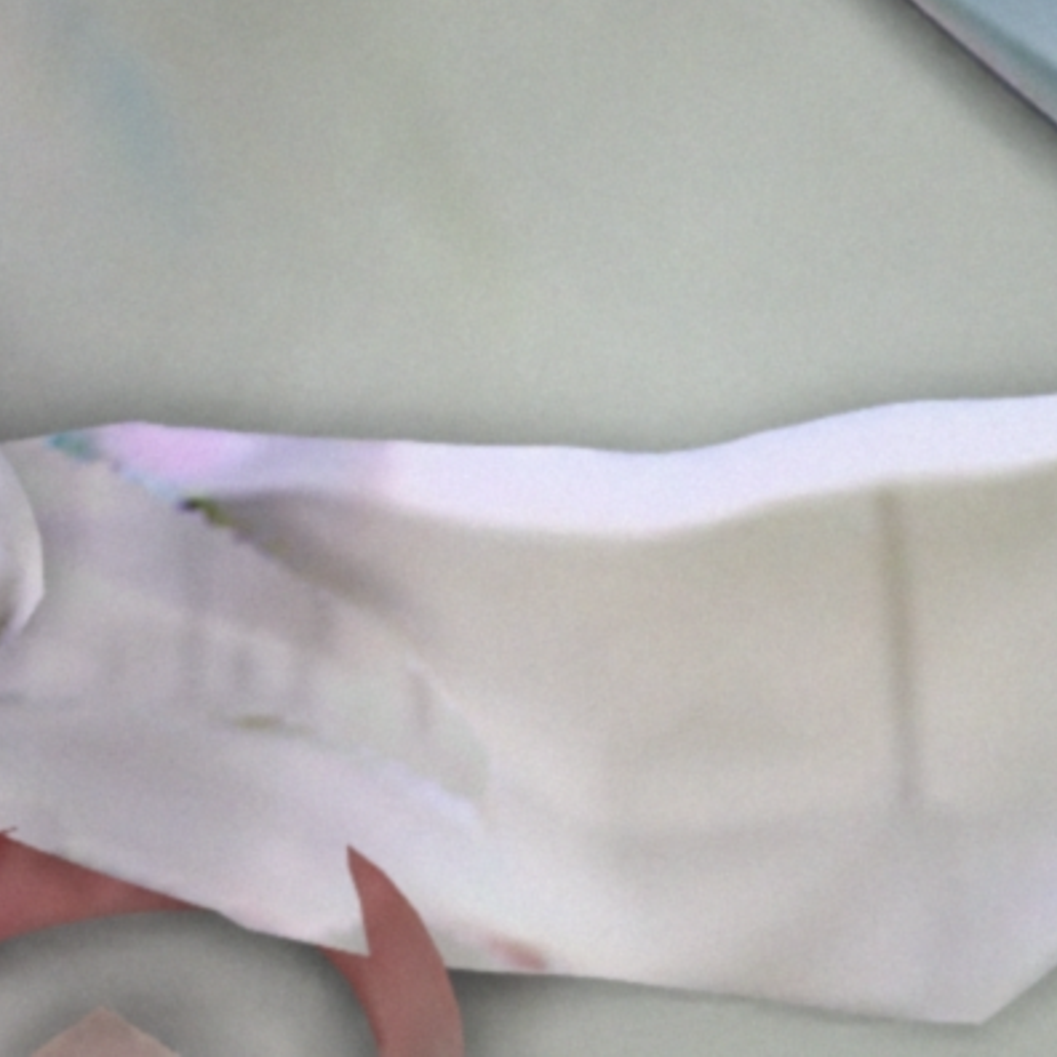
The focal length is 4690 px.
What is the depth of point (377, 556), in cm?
39.4
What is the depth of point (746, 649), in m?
0.399
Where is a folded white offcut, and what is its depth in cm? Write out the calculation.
Pixel: (810, 663)
Endpoints: (547, 445), (568, 973)
Size in the image = √((568 − 547)² + (973 − 445)²) = 528 px
True size ≈ 4.5 cm
Distance from the camera = focal length × true size / size in the image = 4690 × 4.5 / 528 = 40.0 cm
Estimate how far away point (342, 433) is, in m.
0.407
